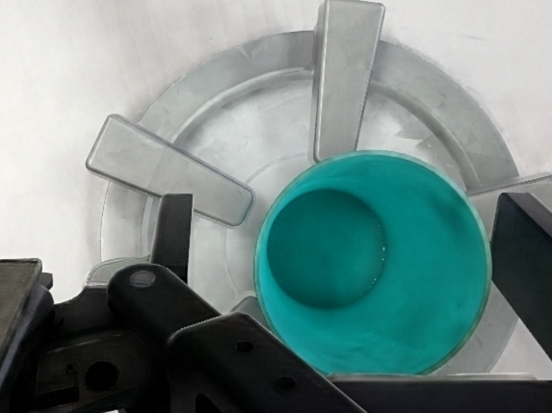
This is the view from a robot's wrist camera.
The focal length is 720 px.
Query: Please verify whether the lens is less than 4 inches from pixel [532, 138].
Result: no
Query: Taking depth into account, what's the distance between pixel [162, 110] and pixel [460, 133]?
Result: 3.6 inches
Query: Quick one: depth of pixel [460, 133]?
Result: 8.7 inches
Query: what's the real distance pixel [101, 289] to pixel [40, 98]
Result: 4.7 inches
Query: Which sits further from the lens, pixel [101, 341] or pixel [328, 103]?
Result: pixel [328, 103]
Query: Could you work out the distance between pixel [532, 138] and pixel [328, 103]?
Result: 2.9 inches
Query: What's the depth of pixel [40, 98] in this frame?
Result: 8.8 inches
